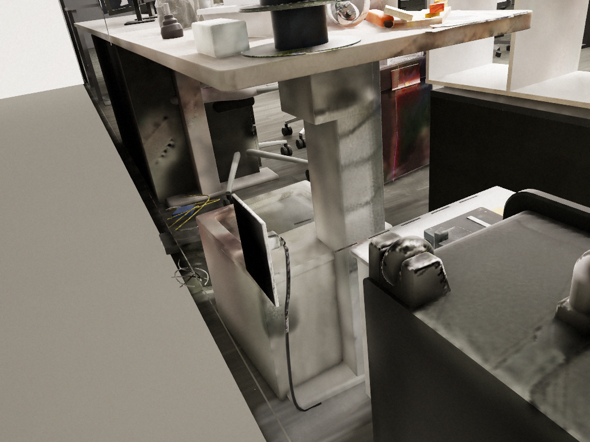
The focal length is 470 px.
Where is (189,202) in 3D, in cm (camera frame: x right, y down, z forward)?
(-49.2, -8.5, 219.7)

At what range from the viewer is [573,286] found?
13.18 inches

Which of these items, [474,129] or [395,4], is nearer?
[395,4]

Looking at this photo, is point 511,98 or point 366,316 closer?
point 366,316

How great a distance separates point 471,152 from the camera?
1362 millimetres

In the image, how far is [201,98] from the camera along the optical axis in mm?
2050

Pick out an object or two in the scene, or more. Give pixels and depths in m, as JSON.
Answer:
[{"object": "filament reel", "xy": [292, 22], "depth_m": 0.750}, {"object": "dark stepped cone", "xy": [168, 25], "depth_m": 1.287}, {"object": "white block", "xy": [209, 39], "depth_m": 0.799}]

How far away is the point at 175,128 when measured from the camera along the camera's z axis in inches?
84.50

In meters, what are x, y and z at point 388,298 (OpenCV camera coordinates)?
(0.080, 0.067, 0.404)

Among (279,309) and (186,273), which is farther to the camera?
(186,273)

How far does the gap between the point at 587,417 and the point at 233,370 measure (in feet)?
3.378

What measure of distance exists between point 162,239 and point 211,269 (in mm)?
636

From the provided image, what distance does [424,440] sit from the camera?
16.72 inches

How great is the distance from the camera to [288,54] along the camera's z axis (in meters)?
0.717

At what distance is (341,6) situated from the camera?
100.9cm

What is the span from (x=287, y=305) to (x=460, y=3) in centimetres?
116.7

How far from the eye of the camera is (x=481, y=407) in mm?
333

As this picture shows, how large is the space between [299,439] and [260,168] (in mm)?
1640
